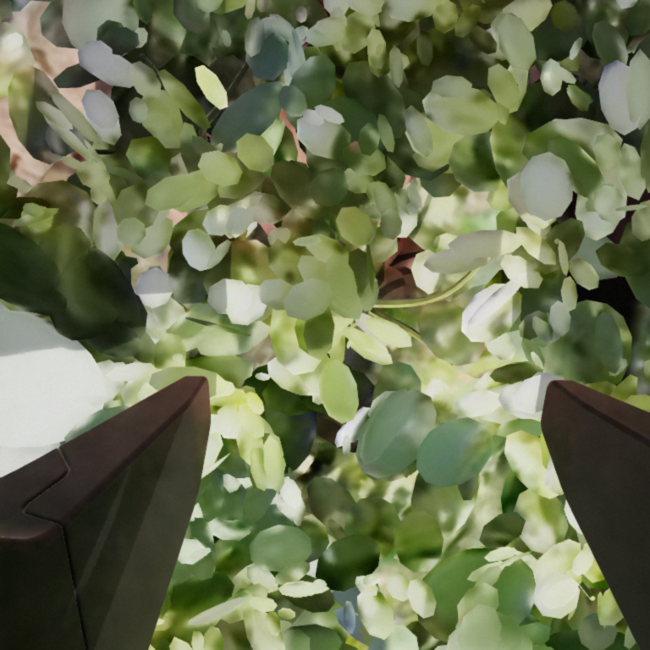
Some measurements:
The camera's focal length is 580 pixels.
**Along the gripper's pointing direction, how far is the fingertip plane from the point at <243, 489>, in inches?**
Approximately 1.2 inches.

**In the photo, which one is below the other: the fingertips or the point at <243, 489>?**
The point at <243, 489> appears below the fingertips in the photo.

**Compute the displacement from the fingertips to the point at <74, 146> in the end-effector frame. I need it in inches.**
Head 2.4 inches to the left, 1.7 inches up and 1.1 inches forward.

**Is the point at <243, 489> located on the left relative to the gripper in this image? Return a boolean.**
True

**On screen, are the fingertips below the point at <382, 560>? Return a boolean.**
False.

